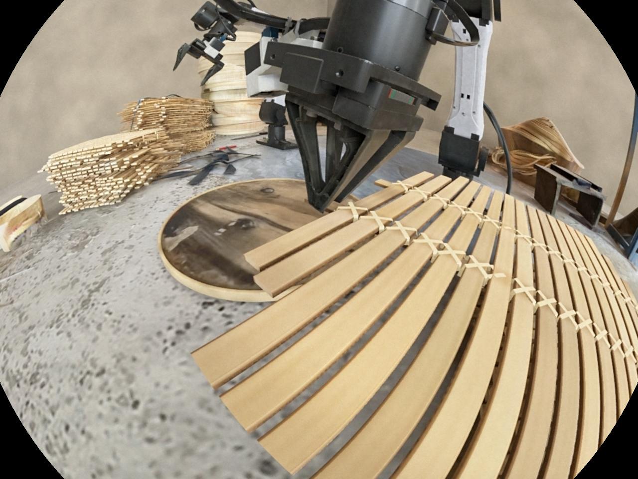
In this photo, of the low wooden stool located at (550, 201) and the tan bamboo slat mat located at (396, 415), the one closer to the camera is the tan bamboo slat mat.
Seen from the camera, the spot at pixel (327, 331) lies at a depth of 7.8 cm.
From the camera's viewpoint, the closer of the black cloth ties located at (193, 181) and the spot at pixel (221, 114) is the black cloth ties located at (193, 181).
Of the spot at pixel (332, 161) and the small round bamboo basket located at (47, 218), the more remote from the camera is the small round bamboo basket located at (47, 218).
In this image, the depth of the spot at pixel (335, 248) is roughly 11.9 cm.
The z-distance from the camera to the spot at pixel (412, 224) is 14.6 cm.
